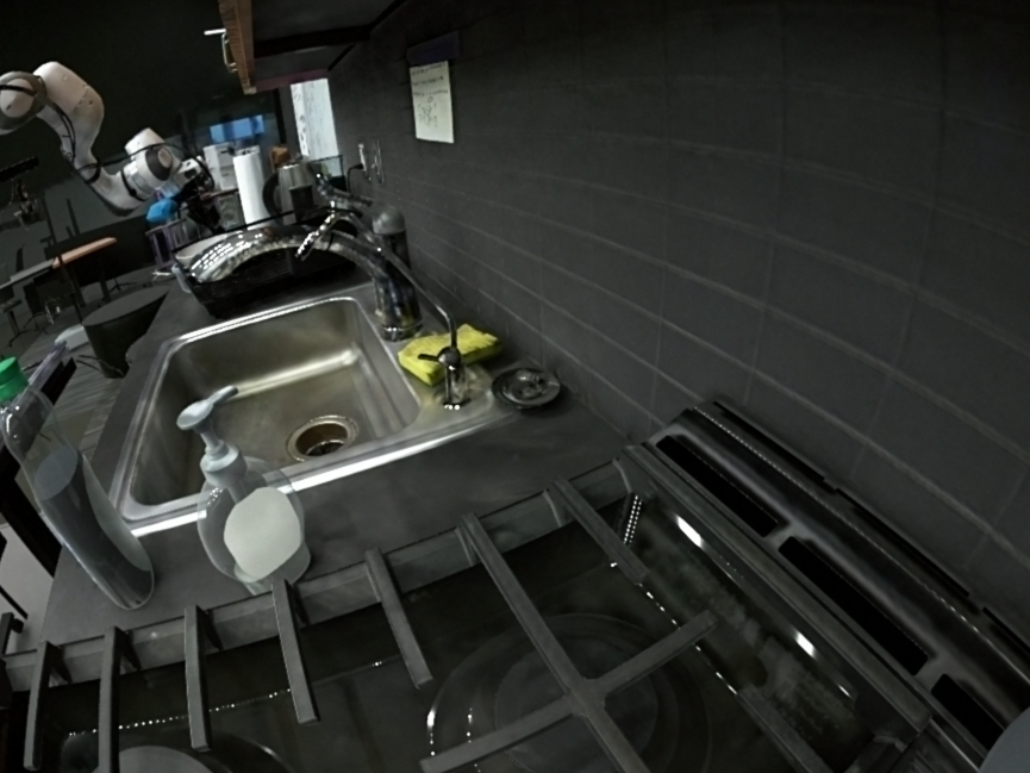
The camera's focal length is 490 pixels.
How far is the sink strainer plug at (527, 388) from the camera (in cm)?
54.7
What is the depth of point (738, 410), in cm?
31.2
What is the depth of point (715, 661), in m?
0.228
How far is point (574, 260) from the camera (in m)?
0.472
